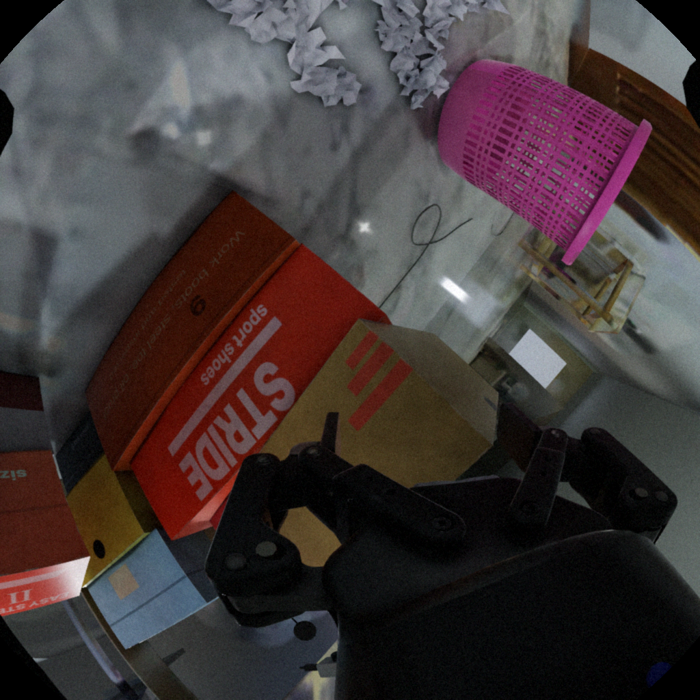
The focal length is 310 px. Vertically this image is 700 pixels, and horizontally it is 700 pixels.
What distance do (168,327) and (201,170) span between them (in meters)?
0.169

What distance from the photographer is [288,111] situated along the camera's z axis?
27.3 centimetres

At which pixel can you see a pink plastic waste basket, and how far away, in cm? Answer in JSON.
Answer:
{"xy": [473, 118], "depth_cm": 48.5}

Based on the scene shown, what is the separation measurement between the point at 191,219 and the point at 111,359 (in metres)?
0.197

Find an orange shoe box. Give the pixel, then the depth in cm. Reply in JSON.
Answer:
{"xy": [179, 311], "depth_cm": 28.5}

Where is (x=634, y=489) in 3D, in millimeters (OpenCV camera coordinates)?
(90, 44, 62)

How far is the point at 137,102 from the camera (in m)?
0.162

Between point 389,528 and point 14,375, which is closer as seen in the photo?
point 389,528

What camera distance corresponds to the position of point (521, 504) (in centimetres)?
6.8

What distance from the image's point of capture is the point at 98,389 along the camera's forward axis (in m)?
0.306

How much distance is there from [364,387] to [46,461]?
0.315 metres

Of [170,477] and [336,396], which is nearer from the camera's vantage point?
[336,396]

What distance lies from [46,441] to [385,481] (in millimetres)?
355

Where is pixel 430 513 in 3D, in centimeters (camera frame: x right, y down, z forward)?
(2.0, 4.1, 7.0)

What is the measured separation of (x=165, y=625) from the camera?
20.6 centimetres

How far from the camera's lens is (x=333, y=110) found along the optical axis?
30.8cm

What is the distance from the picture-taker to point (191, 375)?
0.278m

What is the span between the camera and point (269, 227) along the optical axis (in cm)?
27.4

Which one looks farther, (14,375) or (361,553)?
(14,375)

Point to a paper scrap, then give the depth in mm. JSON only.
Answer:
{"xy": [390, 20], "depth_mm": 222}
